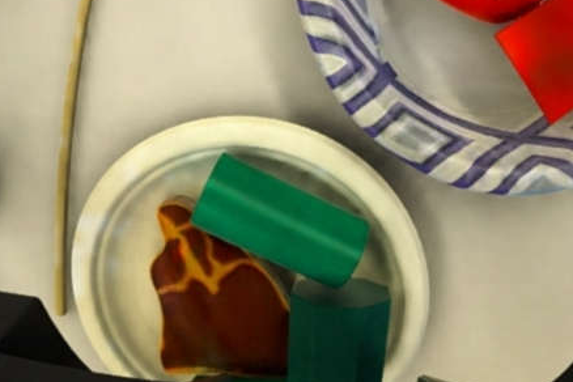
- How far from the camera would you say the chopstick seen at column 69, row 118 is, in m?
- 0.181 m.
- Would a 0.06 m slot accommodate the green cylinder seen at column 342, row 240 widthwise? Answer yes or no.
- Yes.
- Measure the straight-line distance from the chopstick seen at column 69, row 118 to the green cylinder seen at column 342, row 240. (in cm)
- 12.3 cm.
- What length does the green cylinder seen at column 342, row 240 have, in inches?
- 2.3 in.
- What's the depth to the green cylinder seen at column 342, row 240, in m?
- 0.163 m.
